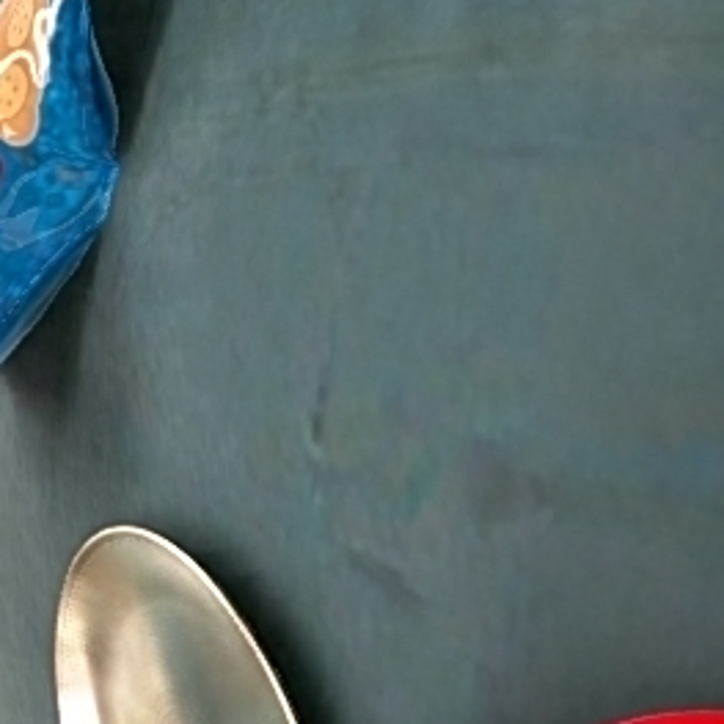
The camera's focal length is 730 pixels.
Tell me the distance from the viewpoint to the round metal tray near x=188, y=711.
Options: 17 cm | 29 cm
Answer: 17 cm
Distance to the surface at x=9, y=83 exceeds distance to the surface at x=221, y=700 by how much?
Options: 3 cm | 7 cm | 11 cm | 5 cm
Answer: 3 cm
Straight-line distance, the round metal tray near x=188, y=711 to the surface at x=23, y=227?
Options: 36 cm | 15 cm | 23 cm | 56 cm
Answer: 15 cm
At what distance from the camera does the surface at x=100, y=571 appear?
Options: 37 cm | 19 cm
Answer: 19 cm
